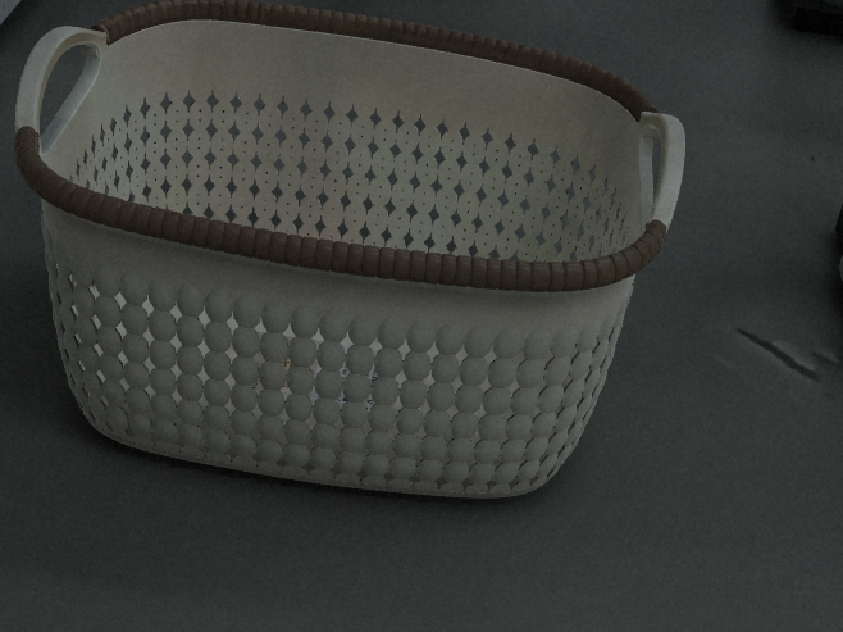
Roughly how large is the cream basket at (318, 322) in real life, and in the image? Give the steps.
Real size ~ 25.4 cm
Opposite edges: (42, 202), (631, 295)
Apparent size = sqrt((631 - 42)**2 + (295 - 202)**2) = 596 px
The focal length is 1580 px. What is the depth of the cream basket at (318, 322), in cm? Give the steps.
Distance = focal length * real size / apparent size = 1580 * 25.4 / 596 = 67.3 cm
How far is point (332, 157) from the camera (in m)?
0.874
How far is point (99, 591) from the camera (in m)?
0.683
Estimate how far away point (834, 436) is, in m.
0.851
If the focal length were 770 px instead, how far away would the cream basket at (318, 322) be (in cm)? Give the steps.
Distance = focal length * real size / apparent size = 770 * 25.4 / 596 = 32.8 cm
